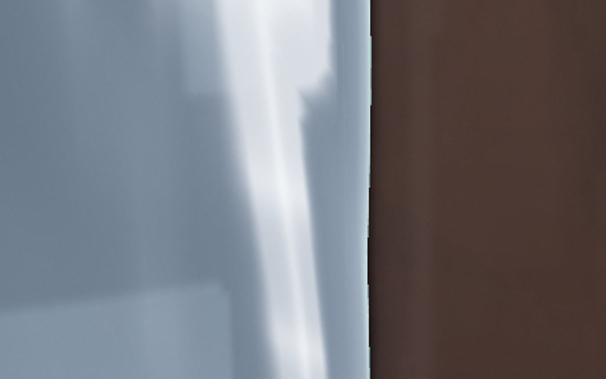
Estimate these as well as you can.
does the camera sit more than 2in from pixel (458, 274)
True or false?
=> true
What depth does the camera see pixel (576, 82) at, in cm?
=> about 8.4cm
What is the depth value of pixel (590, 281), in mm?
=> about 84mm
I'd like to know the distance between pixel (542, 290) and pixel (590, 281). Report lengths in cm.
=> about 0.5cm
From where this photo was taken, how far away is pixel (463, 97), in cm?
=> about 9.5cm
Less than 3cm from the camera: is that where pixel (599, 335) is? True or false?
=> false
